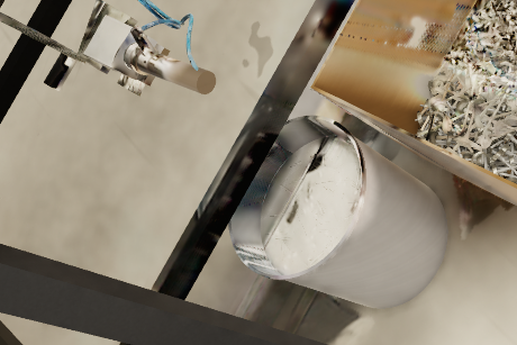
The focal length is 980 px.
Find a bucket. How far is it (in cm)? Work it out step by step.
Position in the image: (380, 251)
Endpoints: (310, 287), (384, 156)
Size in the image = sqrt((384 - 310)^2 + (287 - 156)^2) = 150 px
True size ≈ 24.7 cm
Depth = focal length * true size / size in the image = 980 * 24.7 / 150 = 161.4 cm
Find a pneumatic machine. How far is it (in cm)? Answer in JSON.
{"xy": [110, 48], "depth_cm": 111.2}
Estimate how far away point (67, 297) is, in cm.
114.7
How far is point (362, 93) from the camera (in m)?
1.66
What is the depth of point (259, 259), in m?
1.63
